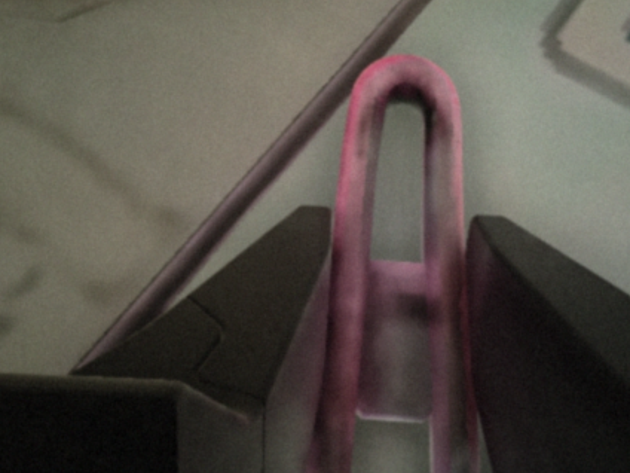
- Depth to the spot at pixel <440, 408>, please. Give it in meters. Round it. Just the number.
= 0.10
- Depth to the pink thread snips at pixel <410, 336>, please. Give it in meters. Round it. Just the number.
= 0.11
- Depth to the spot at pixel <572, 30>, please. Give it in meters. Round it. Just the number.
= 0.15
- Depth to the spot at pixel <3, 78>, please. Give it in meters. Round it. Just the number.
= 0.14
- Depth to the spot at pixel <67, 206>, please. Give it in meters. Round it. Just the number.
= 0.13
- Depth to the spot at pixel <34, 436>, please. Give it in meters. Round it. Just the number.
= 0.04
